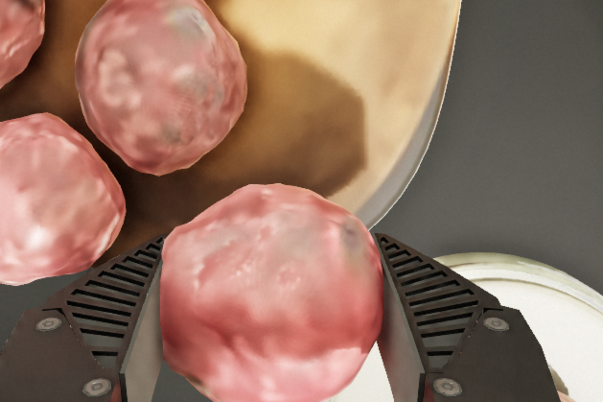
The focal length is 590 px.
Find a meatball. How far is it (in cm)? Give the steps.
Pixel: (275, 266)
Edge pixels: (160, 292), (383, 292)
Span in pixels = 383 - 160 = 223 px
True span ≈ 5.9 cm
Distance = focal length * true span / span in pixels = 590 * 5.9 / 223 = 15.6 cm
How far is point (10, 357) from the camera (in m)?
0.127
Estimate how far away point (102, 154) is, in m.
0.250
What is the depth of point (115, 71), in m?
0.194
